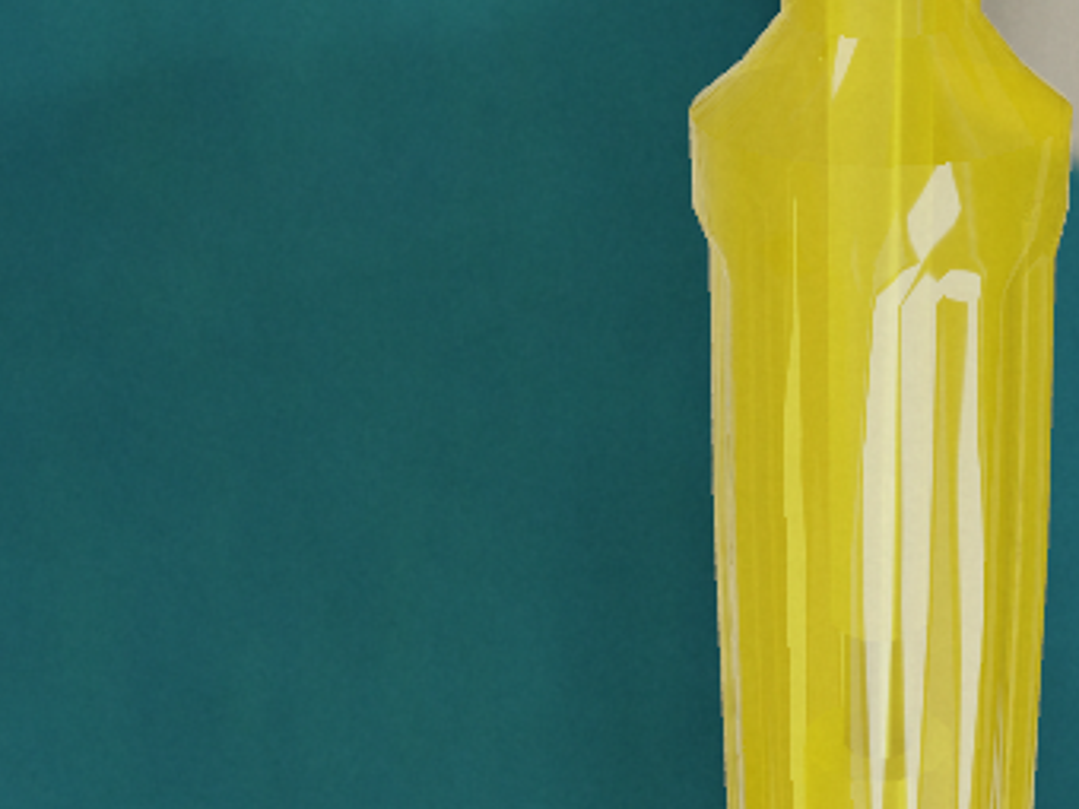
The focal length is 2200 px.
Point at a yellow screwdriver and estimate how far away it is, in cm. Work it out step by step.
Position in the image: (909, 436)
Opposite edges: (714, 520), (1046, 520)
Span in pixels = 1046 - 714 = 332 px
Physical span ≈ 1.3 cm
Distance from the camera = focal length × physical span / span in pixels = 2200 × 1.3 / 332 = 8.6 cm
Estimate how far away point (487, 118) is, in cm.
8.8
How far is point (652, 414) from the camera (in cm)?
9.6
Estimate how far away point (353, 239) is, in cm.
8.9
